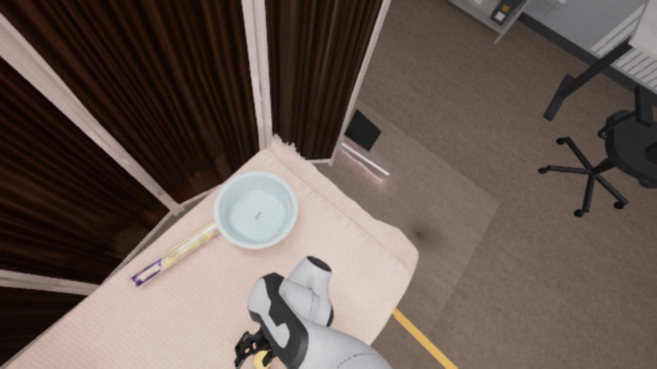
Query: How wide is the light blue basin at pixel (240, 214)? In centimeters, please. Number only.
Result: 25.6
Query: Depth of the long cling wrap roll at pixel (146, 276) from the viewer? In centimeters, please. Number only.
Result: 86.0
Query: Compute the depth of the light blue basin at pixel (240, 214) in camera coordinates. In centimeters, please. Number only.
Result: 100.1
